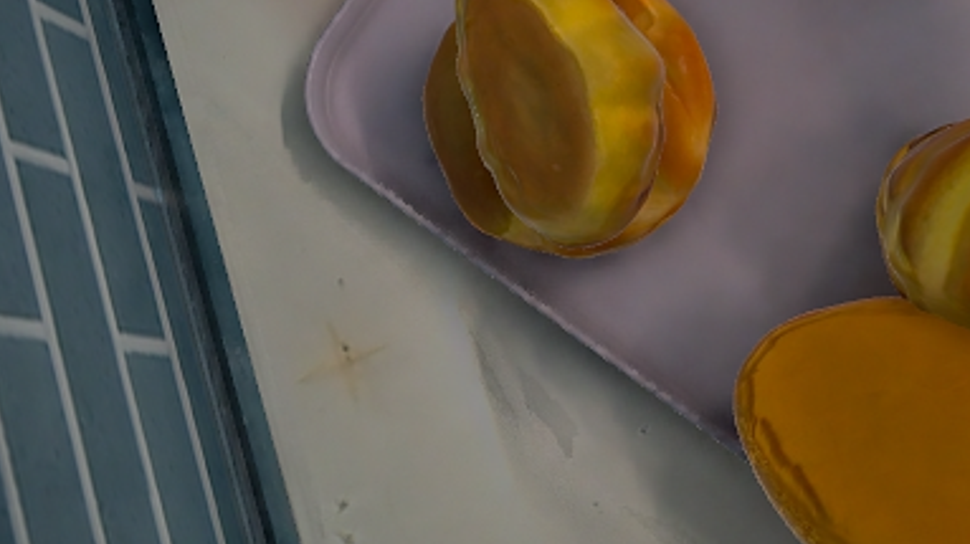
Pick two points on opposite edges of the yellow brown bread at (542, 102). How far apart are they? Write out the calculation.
True span ~ 6.5 cm
Edge pixels: (474, 121), (665, 69)
Span in pixels = sqrt((665 - 474)**2 + (121 - 69)**2) = 198 px
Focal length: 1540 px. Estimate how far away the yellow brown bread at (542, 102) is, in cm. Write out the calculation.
Depth = focal length * true span / span in pixels = 1540 * 6.5 / 198 = 50.6 cm
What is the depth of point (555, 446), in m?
0.537
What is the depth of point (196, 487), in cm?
54.1
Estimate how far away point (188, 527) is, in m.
0.526
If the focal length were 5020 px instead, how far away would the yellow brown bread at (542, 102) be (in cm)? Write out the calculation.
Depth = focal length * true span / span in pixels = 5020 * 6.5 / 198 = 164.8 cm
